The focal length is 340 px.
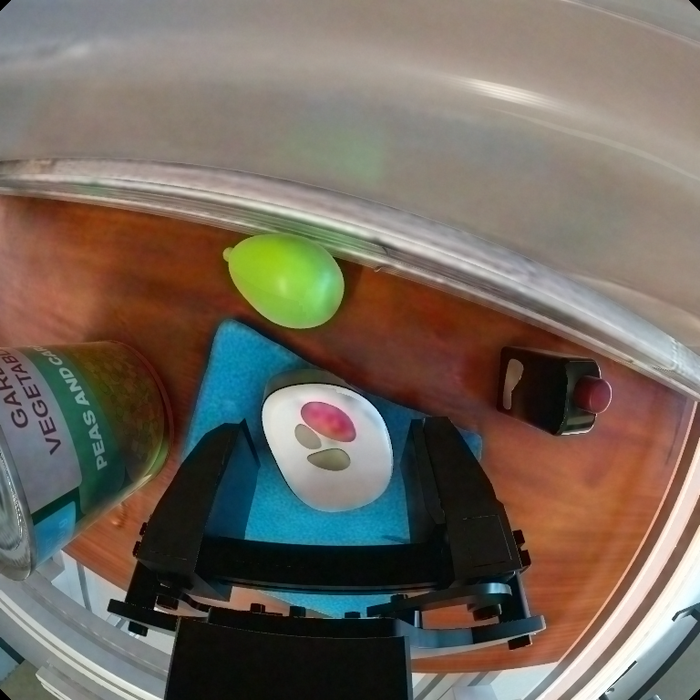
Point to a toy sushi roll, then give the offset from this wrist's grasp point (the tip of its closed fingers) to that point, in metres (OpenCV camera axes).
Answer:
[334, 422], offset (0.003, -0.012, -0.023)

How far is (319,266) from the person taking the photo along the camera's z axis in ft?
0.29

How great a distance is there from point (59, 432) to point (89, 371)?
1.12 inches

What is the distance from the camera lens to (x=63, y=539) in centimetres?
5.7

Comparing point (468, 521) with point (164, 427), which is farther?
point (164, 427)

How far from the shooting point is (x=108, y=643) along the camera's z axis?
0.12m

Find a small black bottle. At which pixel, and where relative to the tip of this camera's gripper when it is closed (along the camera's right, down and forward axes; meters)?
(550,404), offset (0.064, -0.014, -0.021)

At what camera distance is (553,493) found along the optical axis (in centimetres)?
12.4

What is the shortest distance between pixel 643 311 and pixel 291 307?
103mm

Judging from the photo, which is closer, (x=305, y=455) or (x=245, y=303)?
(x=305, y=455)

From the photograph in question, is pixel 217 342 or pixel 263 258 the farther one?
pixel 217 342

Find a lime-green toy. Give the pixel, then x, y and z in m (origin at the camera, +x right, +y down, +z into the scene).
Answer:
[292,284], at (-0.015, -0.017, 0.087)

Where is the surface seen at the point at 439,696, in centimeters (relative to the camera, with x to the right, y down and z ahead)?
(7.0, 27.2, 15.5)

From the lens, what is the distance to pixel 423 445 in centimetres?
8.9

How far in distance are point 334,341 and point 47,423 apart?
9.5cm

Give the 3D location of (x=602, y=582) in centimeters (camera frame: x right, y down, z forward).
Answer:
(15.4, 14.2, 12.8)

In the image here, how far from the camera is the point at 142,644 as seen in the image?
12.6 centimetres

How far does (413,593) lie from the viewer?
126mm

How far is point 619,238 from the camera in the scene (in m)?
0.05

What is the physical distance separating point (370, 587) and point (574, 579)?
157mm
